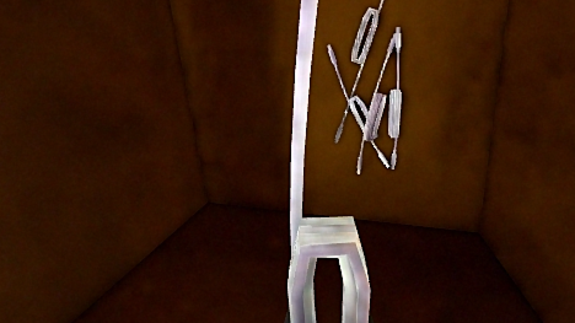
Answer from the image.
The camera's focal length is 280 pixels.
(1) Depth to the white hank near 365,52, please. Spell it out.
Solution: Four hundred two millimetres
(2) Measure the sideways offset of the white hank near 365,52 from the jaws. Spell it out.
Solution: Right: fifty-nine millimetres
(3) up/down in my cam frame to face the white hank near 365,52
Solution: Up
